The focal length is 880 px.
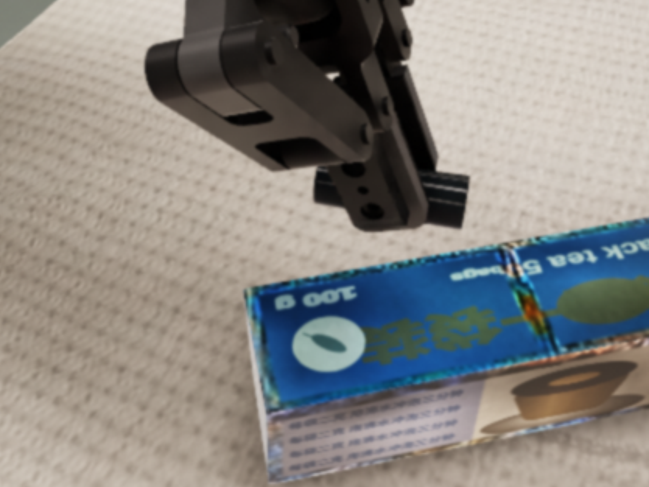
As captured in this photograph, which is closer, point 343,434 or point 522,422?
point 343,434

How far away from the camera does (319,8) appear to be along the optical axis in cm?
19.3

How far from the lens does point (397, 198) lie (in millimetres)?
238

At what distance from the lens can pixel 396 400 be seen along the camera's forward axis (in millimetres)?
280

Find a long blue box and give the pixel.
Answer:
(469, 357)

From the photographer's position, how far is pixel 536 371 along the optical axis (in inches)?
11.25

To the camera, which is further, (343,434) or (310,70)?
(343,434)

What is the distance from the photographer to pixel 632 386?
308 millimetres

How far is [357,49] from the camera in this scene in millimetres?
202

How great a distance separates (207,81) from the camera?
162mm

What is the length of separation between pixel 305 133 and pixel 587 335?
0.472 feet

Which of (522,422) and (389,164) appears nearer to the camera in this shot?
(389,164)

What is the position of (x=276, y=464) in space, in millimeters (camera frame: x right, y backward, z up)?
(-16, -295, -73)

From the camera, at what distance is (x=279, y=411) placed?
10.60 inches

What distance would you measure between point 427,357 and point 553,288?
5.2cm

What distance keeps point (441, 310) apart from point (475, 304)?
0.038 feet

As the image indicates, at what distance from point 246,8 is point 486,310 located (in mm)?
157

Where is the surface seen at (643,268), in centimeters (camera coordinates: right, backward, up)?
(10.8, -30.6, -0.8)
